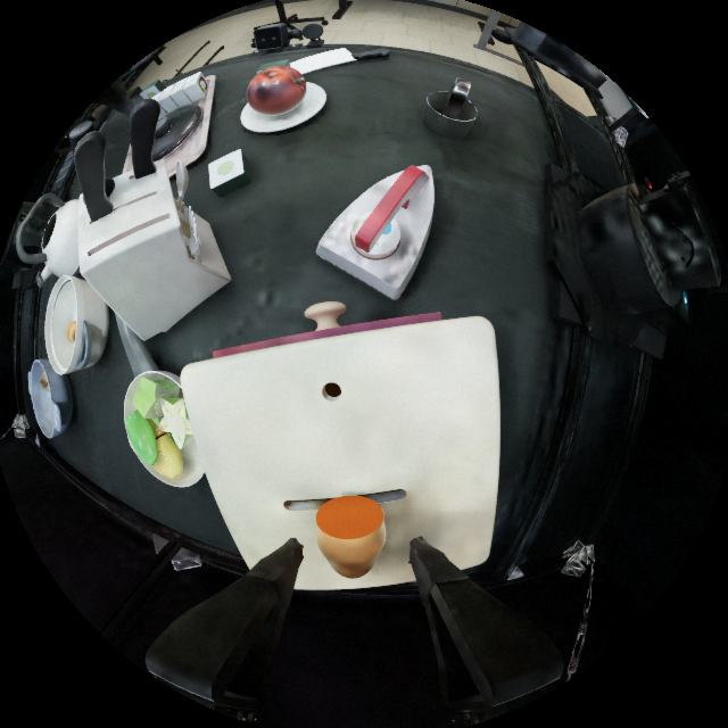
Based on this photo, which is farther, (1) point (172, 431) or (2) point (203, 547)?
(2) point (203, 547)

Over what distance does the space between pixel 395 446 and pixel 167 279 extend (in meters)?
0.180

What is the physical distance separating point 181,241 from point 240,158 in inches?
5.40

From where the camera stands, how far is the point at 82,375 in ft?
0.696

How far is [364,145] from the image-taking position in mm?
194

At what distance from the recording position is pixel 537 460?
228mm

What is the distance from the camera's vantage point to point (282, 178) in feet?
0.647

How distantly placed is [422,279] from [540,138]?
0.947 ft

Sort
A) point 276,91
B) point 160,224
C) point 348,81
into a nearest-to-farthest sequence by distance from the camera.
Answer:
point 160,224
point 276,91
point 348,81

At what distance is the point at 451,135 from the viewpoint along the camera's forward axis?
18.8cm

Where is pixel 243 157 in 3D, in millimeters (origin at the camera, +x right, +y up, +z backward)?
(-118, 203, -179)

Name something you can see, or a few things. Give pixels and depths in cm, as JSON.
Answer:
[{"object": "pink tray", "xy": [196, 147], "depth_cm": 18.7}, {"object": "toy knife", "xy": [142, 170], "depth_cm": 8.4}, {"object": "white wedge-shaped appliance", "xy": [399, 212], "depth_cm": 17.9}, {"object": "white knife block", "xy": [127, 257], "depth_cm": 9.3}, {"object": "red toy apple", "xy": [274, 94], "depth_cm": 14.3}, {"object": "white round pot", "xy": [89, 334], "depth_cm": 16.2}]

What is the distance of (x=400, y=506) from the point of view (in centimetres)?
11.0

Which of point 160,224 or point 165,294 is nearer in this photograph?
point 160,224

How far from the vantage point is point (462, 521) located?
0.368 ft

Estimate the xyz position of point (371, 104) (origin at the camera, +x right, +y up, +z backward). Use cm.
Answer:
(0.8, 29.2, -18.8)

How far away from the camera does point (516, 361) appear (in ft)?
0.708

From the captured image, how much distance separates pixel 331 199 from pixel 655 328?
1.443 ft
